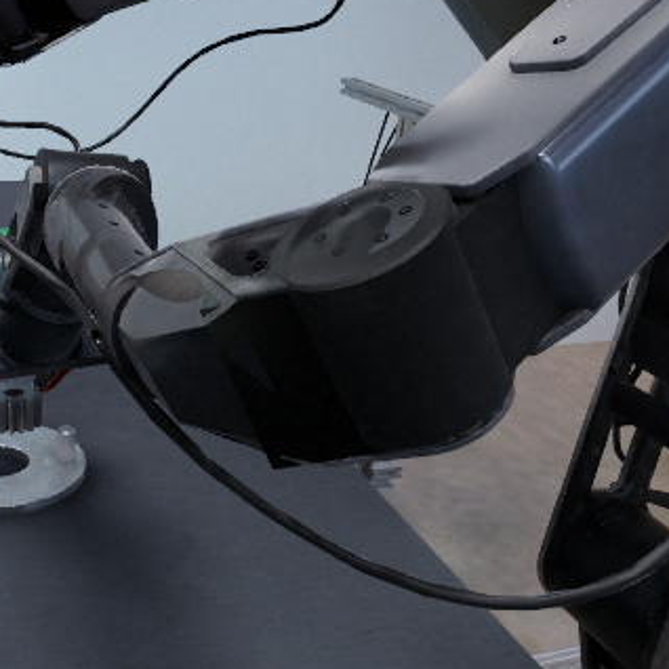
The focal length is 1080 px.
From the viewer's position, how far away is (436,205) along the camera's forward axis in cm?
36.7

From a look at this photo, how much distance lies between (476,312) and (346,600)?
0.384 metres

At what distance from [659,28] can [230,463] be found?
0.541 meters

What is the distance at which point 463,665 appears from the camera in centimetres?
66.7

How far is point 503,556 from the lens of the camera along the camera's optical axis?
2497 mm

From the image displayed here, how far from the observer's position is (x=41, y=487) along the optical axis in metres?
0.779

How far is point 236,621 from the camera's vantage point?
0.675 metres

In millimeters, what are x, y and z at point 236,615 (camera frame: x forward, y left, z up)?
(681, 62, -177)

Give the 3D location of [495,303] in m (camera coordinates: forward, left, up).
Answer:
(0.384, -0.053, 0.010)

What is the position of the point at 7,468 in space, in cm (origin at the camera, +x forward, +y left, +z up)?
(81.4, 25.4, -10.5)

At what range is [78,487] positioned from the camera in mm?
801

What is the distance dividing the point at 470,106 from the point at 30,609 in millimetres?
424

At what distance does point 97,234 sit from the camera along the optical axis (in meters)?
0.487

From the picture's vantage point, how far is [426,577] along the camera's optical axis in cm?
75.0

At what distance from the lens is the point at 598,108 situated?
39.0cm
